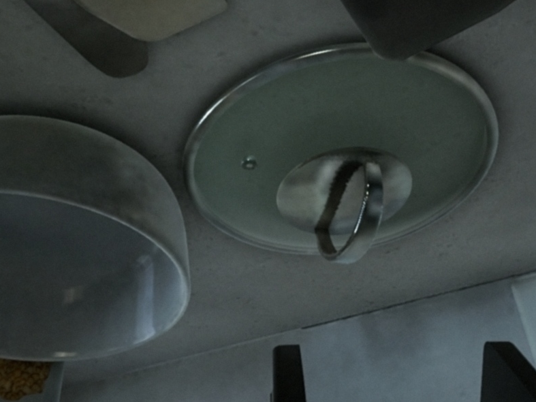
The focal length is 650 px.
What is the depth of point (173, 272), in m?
0.396
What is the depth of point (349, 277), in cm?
48.5
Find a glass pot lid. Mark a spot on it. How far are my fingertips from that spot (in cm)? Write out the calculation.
Where the fingertips would meet: at (387, 374), depth ≈ 16.5 cm
Glass pot lid: at (381, 132), depth ≈ 33.2 cm
Forward = object depth - fingertip depth = 33.2 - 16.5 = 16.7 cm
Right of the fingertips ≈ 3.0 cm
Down from the fingertips ≈ -7.7 cm
Total distance = √(forward² + right² + down²) = √(16.7² + 3.0² + (-7.7)²) = 18.6 cm
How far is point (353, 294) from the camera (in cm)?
50.4
